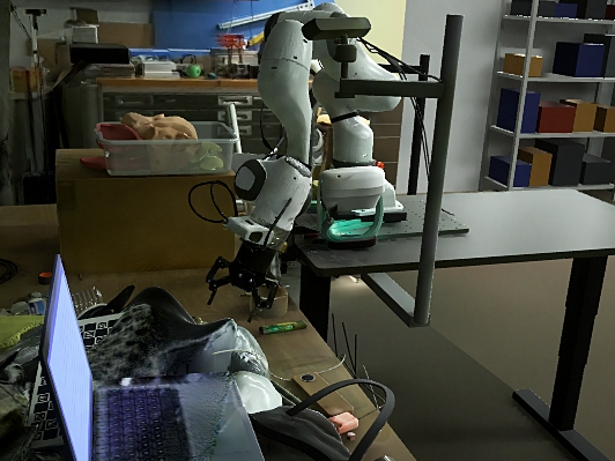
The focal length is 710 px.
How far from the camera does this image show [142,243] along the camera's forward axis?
188.2 centimetres

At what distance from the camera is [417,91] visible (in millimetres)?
1378

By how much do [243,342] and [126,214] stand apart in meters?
0.637

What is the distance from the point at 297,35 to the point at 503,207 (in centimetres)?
108.9

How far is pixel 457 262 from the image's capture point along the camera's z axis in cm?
182.6

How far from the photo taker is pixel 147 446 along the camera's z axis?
980mm

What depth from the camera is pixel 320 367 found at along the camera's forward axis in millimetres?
1461

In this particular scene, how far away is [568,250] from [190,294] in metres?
1.020

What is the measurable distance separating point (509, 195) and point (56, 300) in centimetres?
186.4

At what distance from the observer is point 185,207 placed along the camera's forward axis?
1.883m

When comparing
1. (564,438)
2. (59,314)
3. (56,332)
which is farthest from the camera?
(564,438)

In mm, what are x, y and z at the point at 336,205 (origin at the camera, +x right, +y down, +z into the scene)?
(75, -65, 1813)

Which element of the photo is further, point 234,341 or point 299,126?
point 299,126

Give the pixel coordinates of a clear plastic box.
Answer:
[157, 156]

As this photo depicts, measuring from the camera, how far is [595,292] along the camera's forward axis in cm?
235.5

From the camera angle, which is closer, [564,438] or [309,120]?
[309,120]

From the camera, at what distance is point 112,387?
3.711ft

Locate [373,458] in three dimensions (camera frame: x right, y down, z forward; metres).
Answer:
(0.111, 0.380, 1.181)
